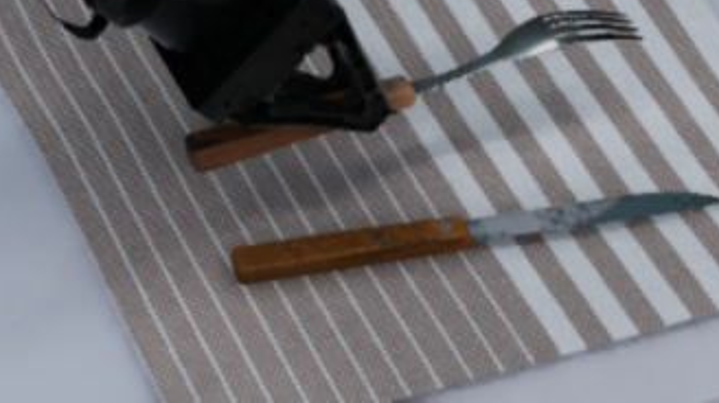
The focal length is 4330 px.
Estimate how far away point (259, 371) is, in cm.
169.5
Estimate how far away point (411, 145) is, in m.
1.799
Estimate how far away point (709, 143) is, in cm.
179.8
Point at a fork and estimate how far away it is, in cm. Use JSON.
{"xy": [527, 36], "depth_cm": 176.6}
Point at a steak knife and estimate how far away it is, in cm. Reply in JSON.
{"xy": [432, 239], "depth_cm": 174.1}
